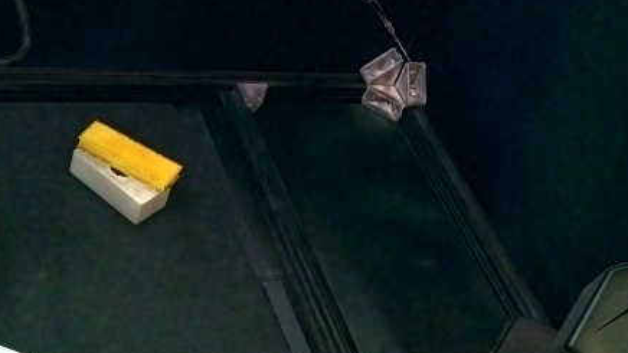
In this image, the spot at pixel (421, 228) is behind the spot at pixel (0, 242) by roughly 0.151 metres.
In this image, the spot at pixel (378, 163) is behind the spot at pixel (182, 273) by roughly 0.164 metres.
In this image, the spot at pixel (287, 68) is behind the spot at pixel (385, 339) by roughly 0.179 metres.
